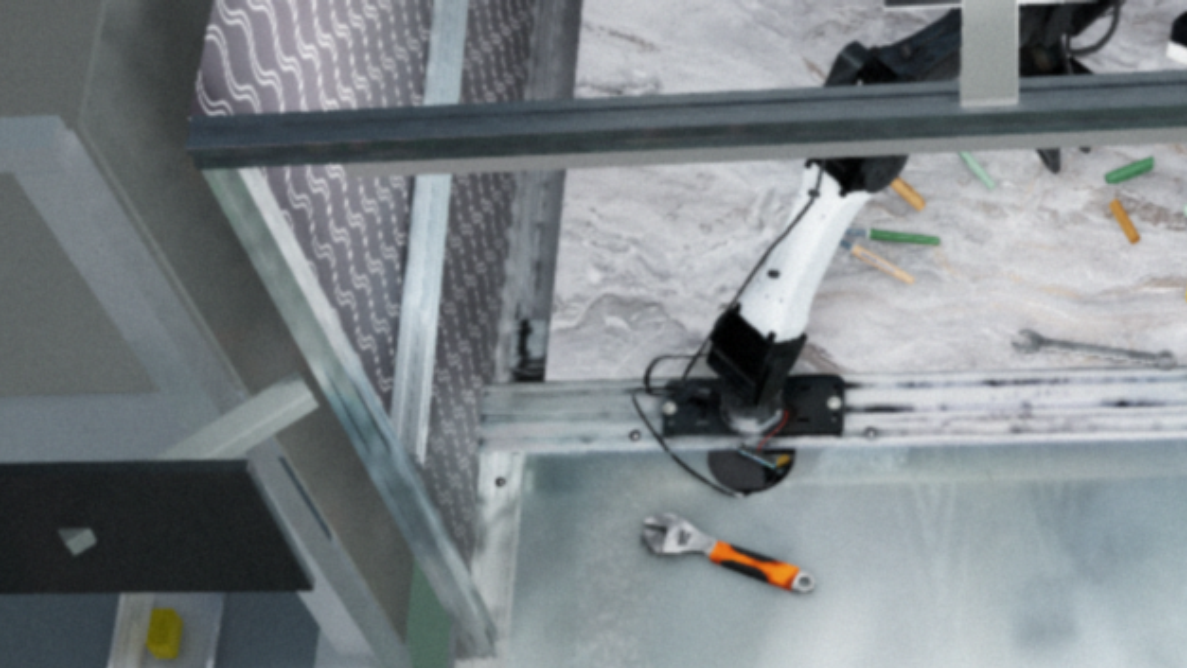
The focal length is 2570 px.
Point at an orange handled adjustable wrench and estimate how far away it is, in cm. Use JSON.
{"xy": [686, 534], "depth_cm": 274.7}
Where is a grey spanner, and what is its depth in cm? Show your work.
Location: (1098, 351)
Edge pixels: (1031, 342), (1177, 360)
Span in pixels = sqrt((1177 - 1031)^2 + (360 - 342)^2) = 147 px
Actual span: about 15.8 cm
Distance = focal length * actual span / span in pixels = 2570 * 15.8 / 147 = 276.2 cm
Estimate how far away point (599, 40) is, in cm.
310.2
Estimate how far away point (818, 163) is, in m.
2.603
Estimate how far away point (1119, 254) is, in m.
2.847
